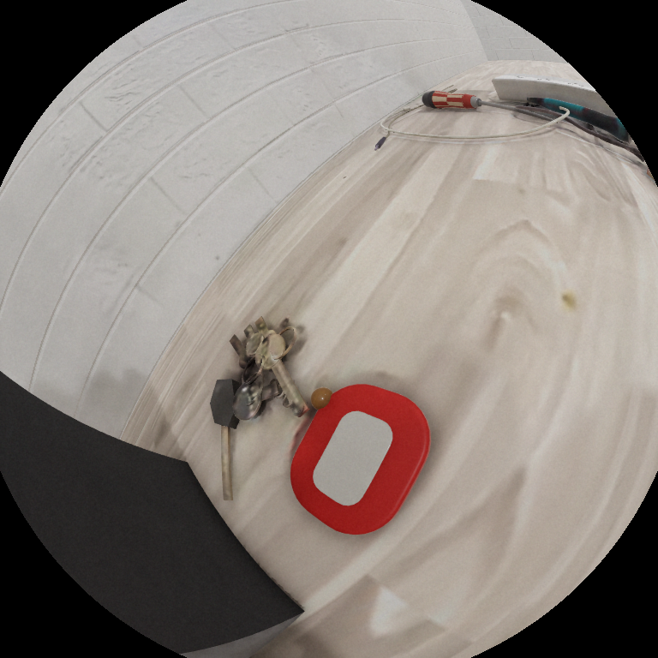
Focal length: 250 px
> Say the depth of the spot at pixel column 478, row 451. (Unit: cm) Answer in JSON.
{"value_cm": 7.6}
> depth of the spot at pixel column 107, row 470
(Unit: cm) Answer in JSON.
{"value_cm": 7.9}
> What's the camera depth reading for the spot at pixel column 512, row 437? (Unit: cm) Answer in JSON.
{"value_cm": 7.1}
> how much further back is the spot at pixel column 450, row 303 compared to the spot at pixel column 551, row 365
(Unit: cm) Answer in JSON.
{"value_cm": 4.2}
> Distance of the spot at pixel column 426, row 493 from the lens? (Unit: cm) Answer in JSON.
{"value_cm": 7.7}
